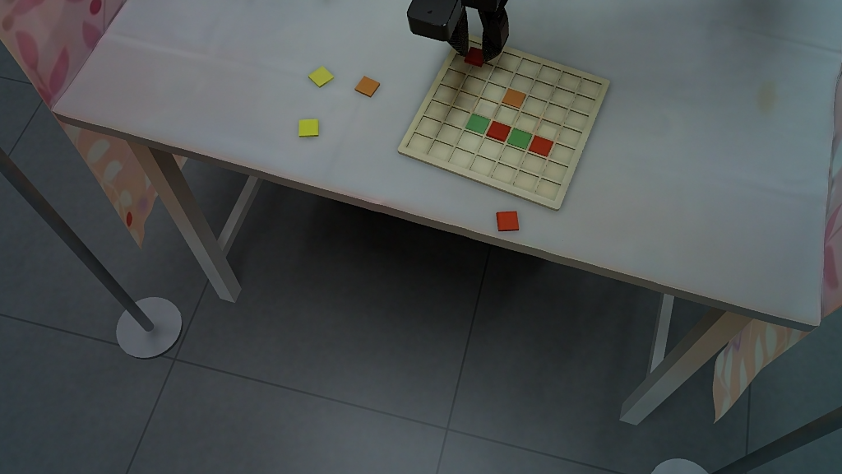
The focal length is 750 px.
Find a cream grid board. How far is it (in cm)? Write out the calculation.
Location: (575, 93)
Endpoints: (429, 89), (584, 146)
Apparent size = sqrt((584 - 429)^2 + (146 - 89)^2) = 165 px
Real size: about 21.8 cm
Distance from the camera = focal length * real size / apparent size = 750 * 21.8 / 165 = 99.1 cm
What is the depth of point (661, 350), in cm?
143.9
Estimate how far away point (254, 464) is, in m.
1.50
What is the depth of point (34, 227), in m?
1.75
